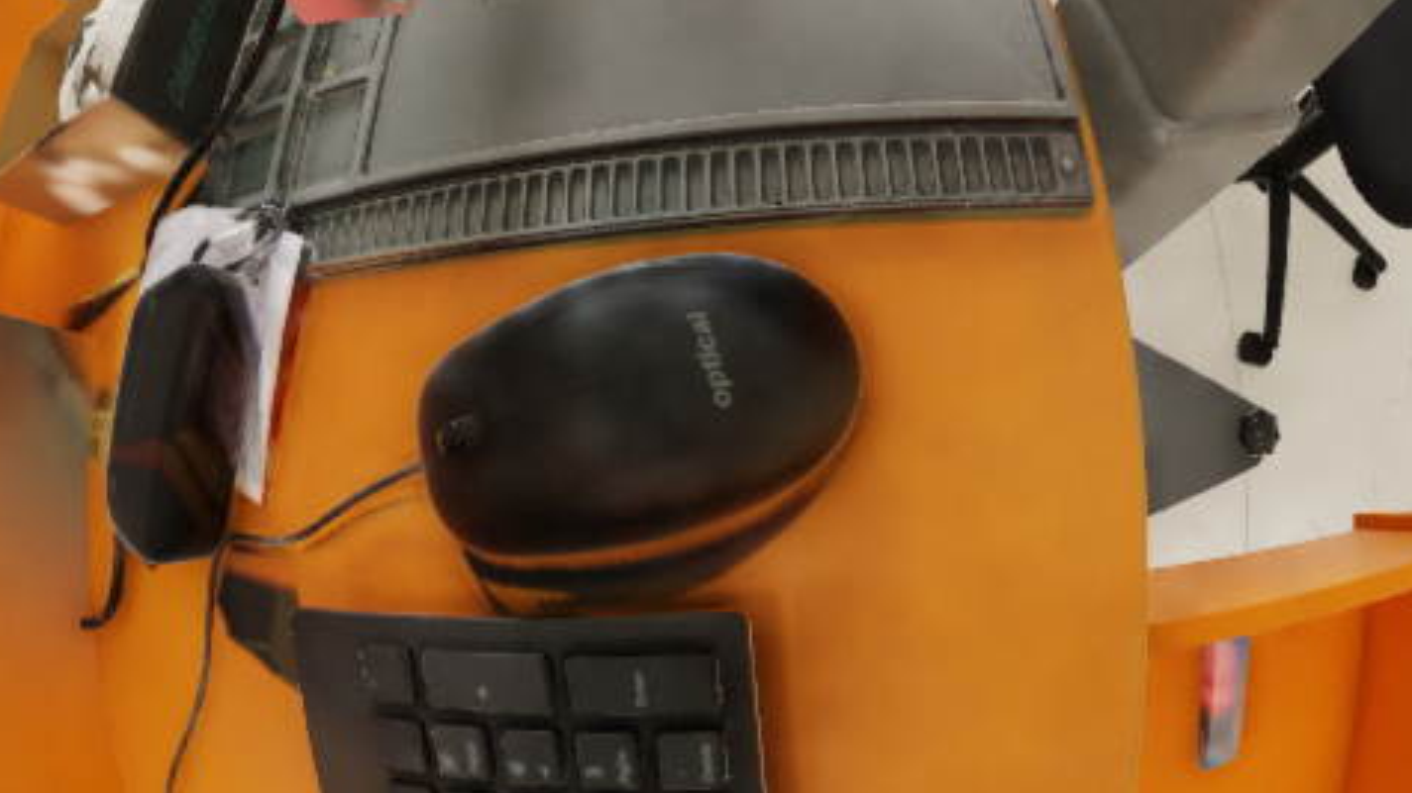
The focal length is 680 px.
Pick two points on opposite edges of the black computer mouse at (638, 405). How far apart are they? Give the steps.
True span ≈ 5.8 cm
Edges: (605, 270), (672, 537)
Apparent span = √((672 − 605)² + (537 − 270)²) = 275 px
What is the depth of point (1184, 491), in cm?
75.8
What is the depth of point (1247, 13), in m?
0.184
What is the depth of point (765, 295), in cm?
14.2
